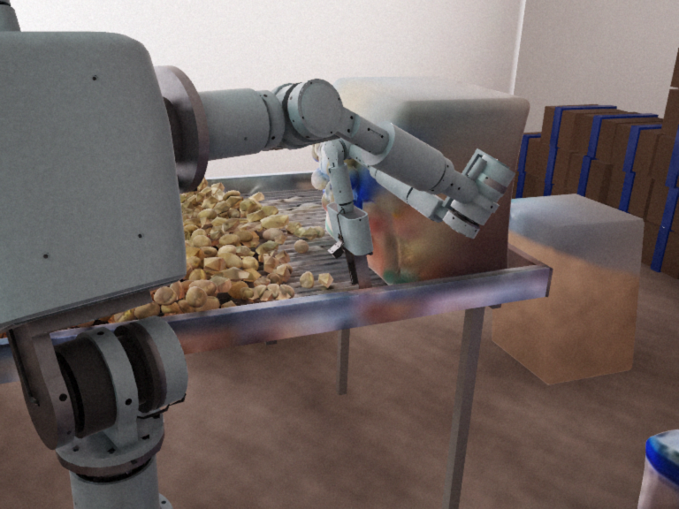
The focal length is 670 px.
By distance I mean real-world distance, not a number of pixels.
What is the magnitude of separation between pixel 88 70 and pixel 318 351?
2410mm

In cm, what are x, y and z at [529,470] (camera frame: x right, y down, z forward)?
(66.1, 75.3, 233.9)

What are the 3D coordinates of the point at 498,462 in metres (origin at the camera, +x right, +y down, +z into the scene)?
(0.561, 0.736, 2.372)

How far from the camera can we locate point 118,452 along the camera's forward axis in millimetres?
750

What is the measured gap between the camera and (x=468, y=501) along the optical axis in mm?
2185

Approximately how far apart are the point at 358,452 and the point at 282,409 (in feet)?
1.254

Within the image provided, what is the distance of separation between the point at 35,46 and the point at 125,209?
192mm

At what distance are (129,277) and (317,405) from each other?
202.2 centimetres

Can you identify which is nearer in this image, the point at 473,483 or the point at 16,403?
the point at 473,483

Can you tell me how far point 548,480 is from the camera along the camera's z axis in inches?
90.39

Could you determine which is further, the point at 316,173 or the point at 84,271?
the point at 316,173

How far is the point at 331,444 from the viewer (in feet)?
7.968

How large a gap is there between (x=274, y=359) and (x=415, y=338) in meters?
0.687

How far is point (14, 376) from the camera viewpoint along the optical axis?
122.7 cm

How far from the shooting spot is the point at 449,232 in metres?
1.582

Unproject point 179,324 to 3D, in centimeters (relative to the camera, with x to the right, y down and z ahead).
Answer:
(-31.3, 13.8, 131.6)

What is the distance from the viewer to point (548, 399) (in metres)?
2.754

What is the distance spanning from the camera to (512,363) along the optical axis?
3.014 meters

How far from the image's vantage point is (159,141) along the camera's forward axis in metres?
0.779

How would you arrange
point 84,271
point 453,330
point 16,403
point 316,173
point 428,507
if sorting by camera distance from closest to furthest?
point 84,271, point 316,173, point 428,507, point 16,403, point 453,330

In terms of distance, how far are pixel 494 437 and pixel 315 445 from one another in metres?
0.672

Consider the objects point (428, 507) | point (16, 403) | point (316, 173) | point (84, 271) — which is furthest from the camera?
point (16, 403)

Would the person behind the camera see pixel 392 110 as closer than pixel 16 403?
Yes
